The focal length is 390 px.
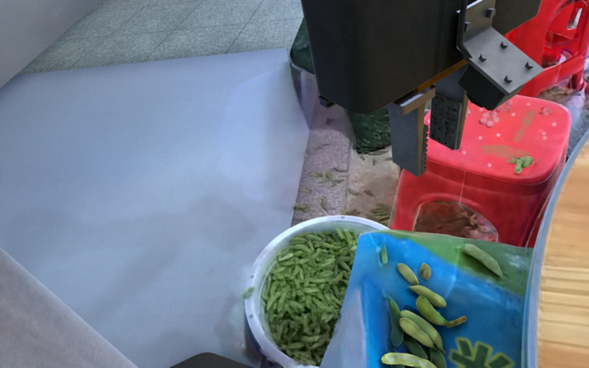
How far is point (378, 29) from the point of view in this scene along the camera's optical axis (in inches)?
6.35

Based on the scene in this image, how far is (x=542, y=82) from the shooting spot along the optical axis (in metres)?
1.462

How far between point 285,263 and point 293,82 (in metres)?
1.301

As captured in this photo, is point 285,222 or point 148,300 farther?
point 285,222

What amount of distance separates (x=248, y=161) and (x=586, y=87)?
1390mm

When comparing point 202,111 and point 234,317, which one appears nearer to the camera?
point 234,317

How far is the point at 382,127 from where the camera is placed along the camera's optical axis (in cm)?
149.4

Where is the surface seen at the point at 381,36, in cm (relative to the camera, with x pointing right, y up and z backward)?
(3.6, 6.2, -16.4)

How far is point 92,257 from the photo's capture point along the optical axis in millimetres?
1390

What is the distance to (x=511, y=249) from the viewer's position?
1.414 ft

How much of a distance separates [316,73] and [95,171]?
182.1 cm

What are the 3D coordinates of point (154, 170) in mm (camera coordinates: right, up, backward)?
(-610, 59, -1700)

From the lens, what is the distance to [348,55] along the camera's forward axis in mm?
169

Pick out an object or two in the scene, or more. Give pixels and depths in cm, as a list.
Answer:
- olive-green pod (410,276): 39.1 cm
- bean pods (392,306): 37.6 cm
- bean pod (433,317): 35.9 cm

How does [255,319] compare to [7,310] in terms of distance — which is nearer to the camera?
[7,310]

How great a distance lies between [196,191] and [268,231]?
39.6 cm

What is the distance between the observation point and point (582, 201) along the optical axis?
319mm

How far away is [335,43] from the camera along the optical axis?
172mm
